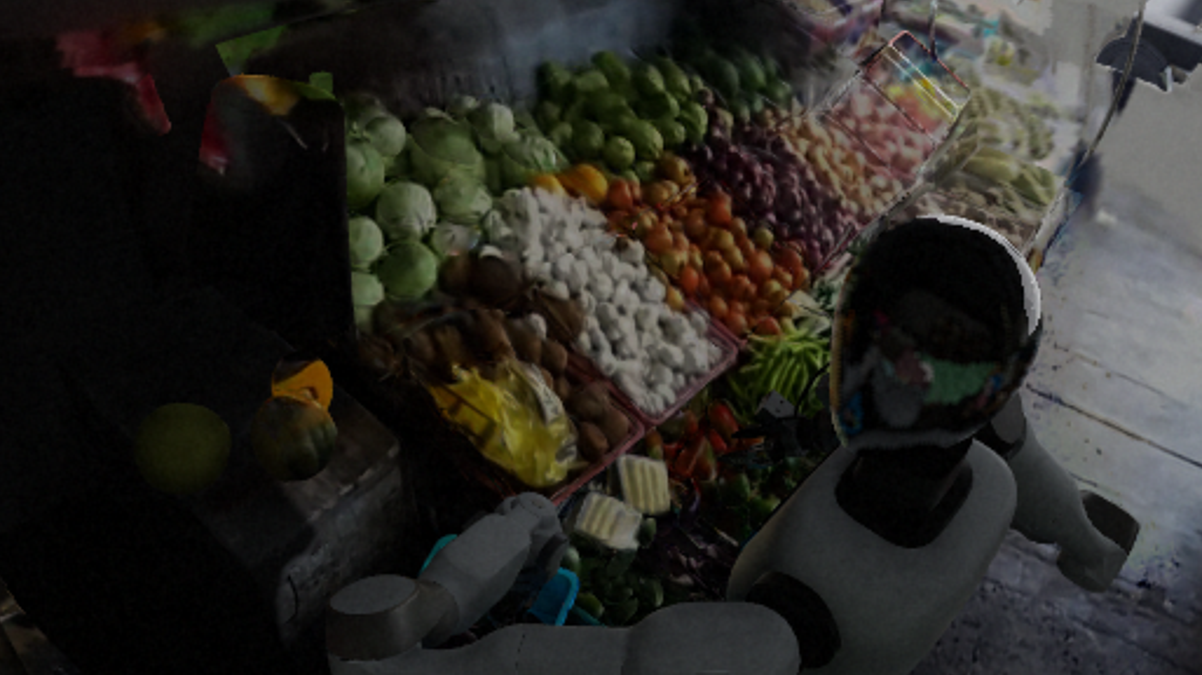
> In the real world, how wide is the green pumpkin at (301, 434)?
0.13 m.
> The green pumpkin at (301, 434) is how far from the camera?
1.27 m.
